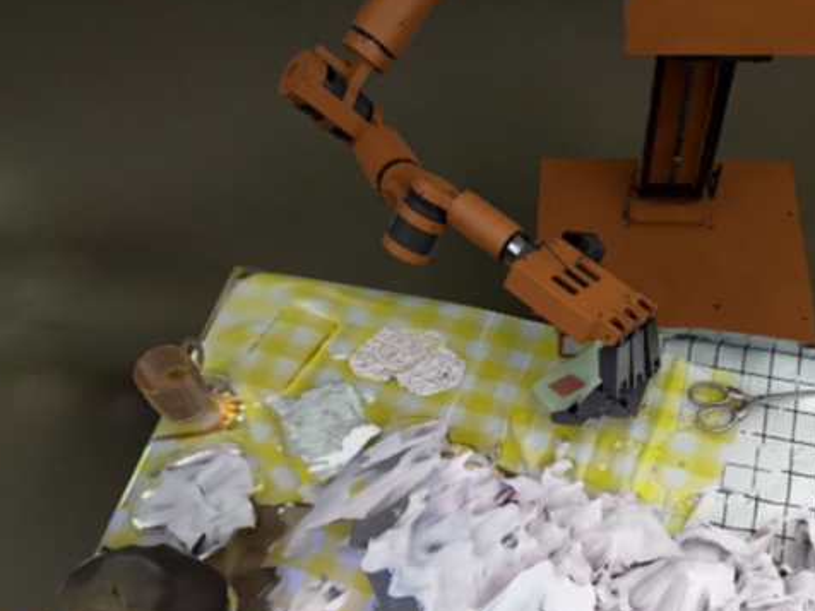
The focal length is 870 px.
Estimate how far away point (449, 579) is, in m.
0.933
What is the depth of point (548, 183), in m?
2.016
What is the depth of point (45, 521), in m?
1.972
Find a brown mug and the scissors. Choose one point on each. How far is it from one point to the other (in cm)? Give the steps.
Brown mug: at (177, 377), depth ~ 120.9 cm
Scissors: at (767, 399), depth ~ 119.4 cm
Offset across the image ~ 81.6 cm
Depth offset = 120.9 - 119.4 = 1.5 cm
Total distance = sqrt(offset across the image**2 + depth offset**2) = sqrt(81.6**2 + 1.5**2) = 81.6 cm
